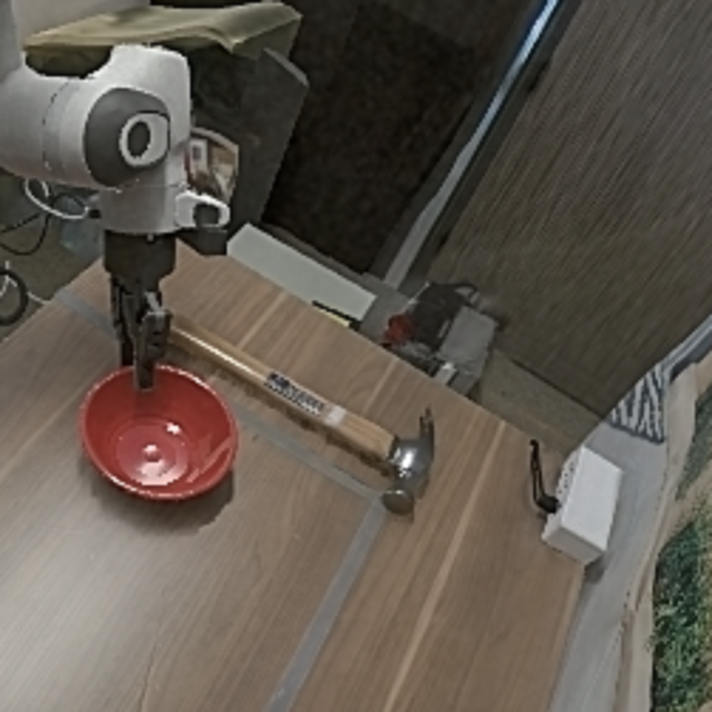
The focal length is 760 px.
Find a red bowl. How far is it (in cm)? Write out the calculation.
Location: (171, 446)
Edges: (80, 431), (238, 431)
Size in the image = 238 − 80 = 158 px
Physical size ≈ 16.4 cm
Depth = focal length × physical size ÷ size in the image = 760 × 16.4 ÷ 158 = 78.9 cm
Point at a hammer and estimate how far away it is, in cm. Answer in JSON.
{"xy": [404, 460], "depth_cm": 84.7}
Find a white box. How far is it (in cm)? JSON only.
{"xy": [565, 529], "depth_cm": 82.8}
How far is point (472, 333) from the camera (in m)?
2.19
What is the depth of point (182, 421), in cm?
81.5
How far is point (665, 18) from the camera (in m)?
1.68
